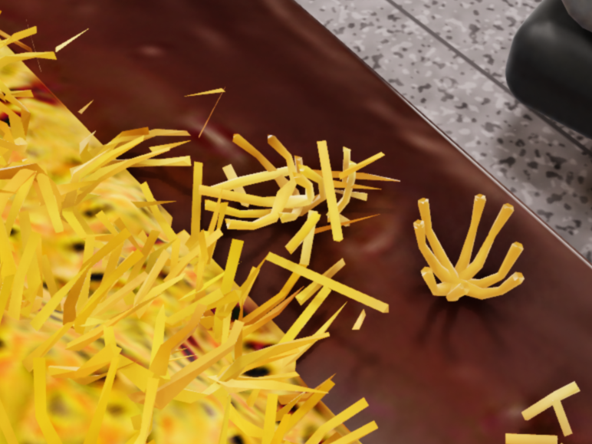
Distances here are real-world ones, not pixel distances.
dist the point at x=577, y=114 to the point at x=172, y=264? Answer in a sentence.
I get 45.6 cm.

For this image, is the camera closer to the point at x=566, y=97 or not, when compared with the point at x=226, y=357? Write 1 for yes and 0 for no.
0

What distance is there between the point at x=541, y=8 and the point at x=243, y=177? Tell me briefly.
Around 44.8 cm, point to point.

